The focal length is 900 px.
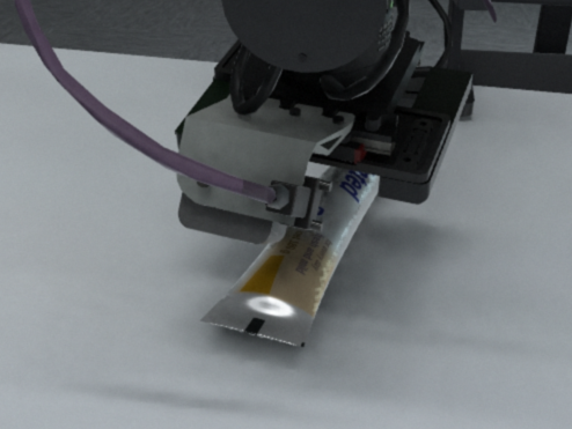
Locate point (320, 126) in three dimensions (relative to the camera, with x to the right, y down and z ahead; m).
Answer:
(0.014, -0.037, 0.380)

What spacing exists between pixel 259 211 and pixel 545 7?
1.513 m

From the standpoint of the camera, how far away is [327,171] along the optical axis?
512 mm

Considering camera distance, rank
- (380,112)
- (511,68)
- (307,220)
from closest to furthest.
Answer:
(307,220)
(380,112)
(511,68)

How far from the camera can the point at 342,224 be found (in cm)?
47.0

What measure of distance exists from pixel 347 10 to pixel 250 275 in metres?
0.164

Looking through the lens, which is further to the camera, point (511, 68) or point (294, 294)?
point (511, 68)

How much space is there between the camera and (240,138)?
1.197ft

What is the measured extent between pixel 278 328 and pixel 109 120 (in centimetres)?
13.7

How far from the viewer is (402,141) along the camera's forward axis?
411 mm

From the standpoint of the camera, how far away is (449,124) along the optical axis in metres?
0.426

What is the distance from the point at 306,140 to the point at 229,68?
0.120 meters

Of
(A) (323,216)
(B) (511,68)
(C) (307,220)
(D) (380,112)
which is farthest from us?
(B) (511,68)

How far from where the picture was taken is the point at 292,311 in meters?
0.411

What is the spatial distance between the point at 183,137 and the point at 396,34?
3.80 inches

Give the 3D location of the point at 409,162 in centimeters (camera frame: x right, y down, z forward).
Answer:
(5.4, -2.3, 39.5)

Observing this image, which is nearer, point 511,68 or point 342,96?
point 342,96

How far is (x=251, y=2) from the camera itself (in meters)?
0.306

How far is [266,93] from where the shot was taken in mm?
362

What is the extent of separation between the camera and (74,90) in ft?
1.028

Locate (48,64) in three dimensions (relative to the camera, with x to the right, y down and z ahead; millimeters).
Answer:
(-83, -53, 314)

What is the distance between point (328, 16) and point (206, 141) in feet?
0.286

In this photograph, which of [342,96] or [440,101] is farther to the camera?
[440,101]
